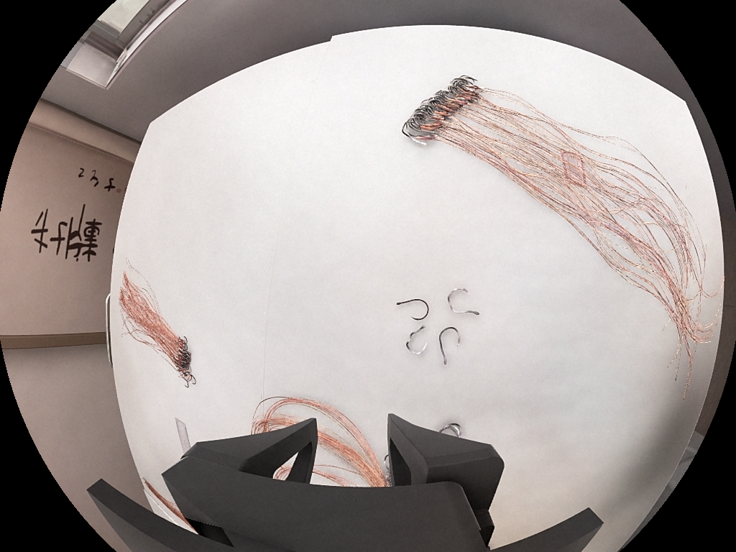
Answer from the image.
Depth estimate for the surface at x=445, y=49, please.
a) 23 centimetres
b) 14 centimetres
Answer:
a
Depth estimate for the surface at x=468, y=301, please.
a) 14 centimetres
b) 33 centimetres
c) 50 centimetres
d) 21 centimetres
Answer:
d
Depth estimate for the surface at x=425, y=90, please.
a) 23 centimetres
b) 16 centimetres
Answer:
a
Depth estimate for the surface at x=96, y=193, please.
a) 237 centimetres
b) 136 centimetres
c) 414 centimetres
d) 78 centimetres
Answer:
d
